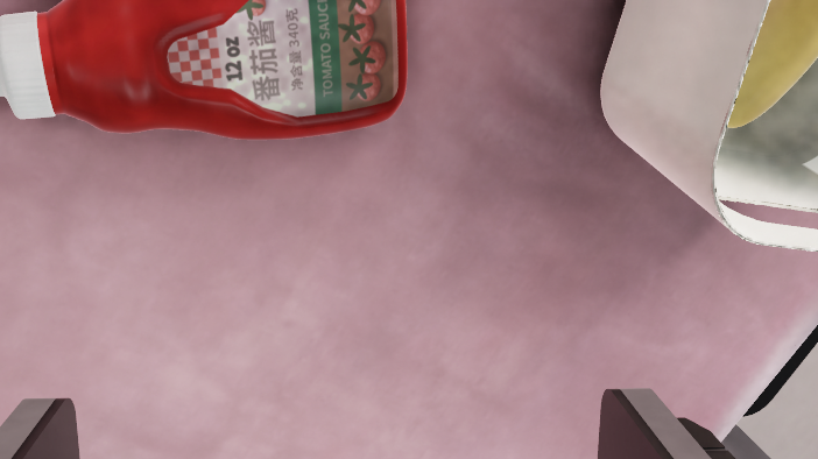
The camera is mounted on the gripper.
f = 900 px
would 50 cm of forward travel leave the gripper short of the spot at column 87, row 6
no
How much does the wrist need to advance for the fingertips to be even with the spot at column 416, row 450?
32.1 cm
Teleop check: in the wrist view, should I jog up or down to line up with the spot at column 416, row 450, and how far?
down: 16.6 cm
